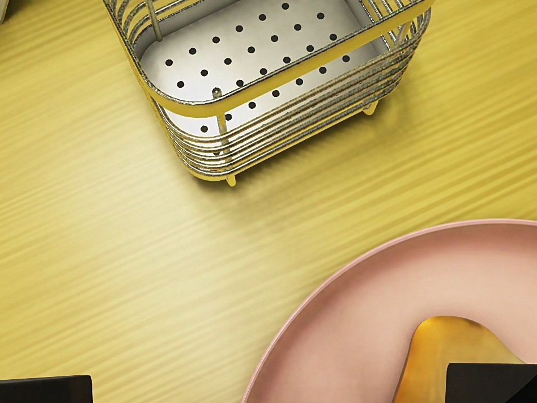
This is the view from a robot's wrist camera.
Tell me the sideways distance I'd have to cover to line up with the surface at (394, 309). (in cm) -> 5.6 cm to the right.
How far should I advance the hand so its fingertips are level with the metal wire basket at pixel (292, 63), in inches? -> ~2.6 in.
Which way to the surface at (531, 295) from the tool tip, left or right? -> Right.
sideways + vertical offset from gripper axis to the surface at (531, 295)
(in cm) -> 11.2 cm to the right, then 1.6 cm down.
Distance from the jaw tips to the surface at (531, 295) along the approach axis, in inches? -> ~5.3 in.
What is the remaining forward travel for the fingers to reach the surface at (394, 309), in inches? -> ~5.3 in.
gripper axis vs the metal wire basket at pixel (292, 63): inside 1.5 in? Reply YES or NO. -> NO.
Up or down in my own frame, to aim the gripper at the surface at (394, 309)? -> Down.
